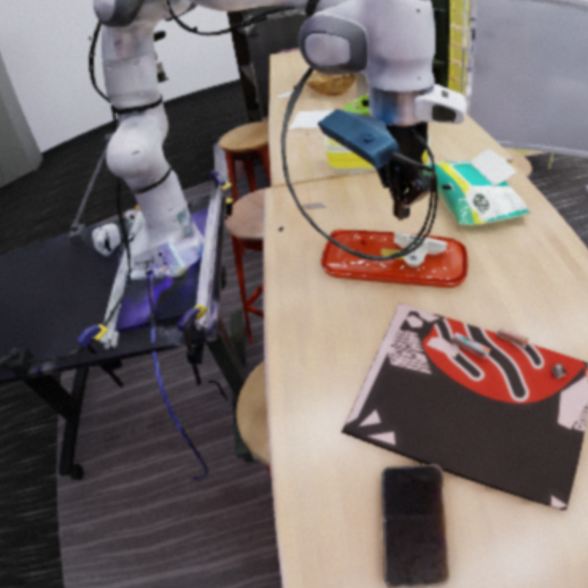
I'd like the distance from the camera to the black smartphone at (423,552). I need it in metres.
Answer:
0.333 m
In this picture, how far from the camera is the green wipes package at (491,196)? I need it in metres.
Answer:
0.681 m
Is pixel (553,386) further away from the camera than pixel (167,480)? (yes/no)
Answer:
no
